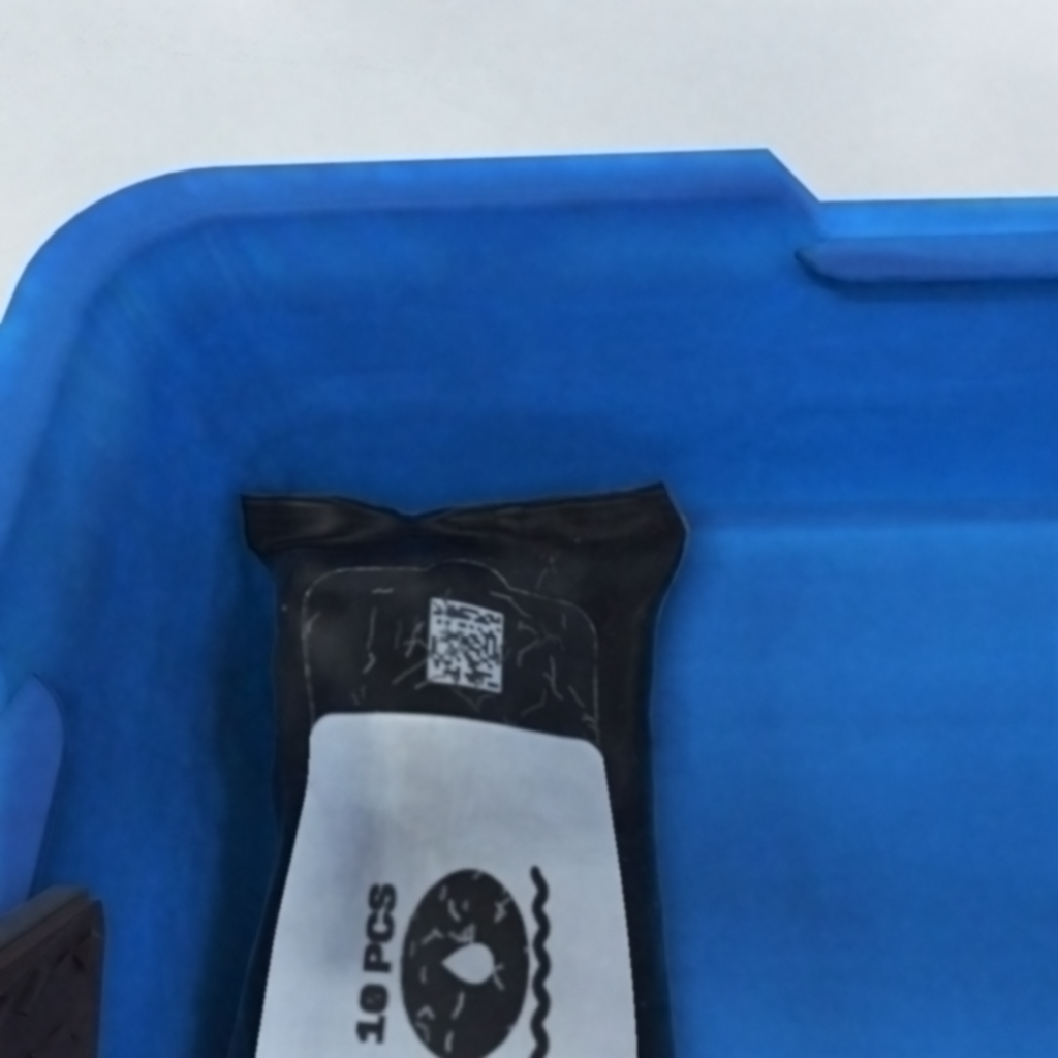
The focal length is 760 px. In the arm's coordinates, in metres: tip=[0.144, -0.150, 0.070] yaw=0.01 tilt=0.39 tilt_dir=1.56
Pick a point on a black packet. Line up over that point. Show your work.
Black packet: pixel (543, 935)
Where the gripper would land: (581, 969)
Offset right in the image ≈ -0.005 m
Offset up in the image ≈ 0.004 m
Image right, in the arm's axes = (cos(yaw), sin(yaw)) = (cos(0.01), sin(0.01)) = (1.000, 0.010)
Image up, in the arm's axes = (-sin(yaw), cos(yaw)) = (-0.010, 1.000)
Move = offset right · image right + offset up · image up = -0.005 · (1.000, 0.010) + 0.004 · (-0.010, 1.000) = (-0.005, 0.004) m
New position = tip + move = (0.144, -0.150) + (-0.005, 0.004) = (0.139, -0.146) m
Length of the move = √((-0.005)² + 0.004²) = 0.006 m
Lined up before moving (within 0.02 m)? 0.006 < 0.02, so yes
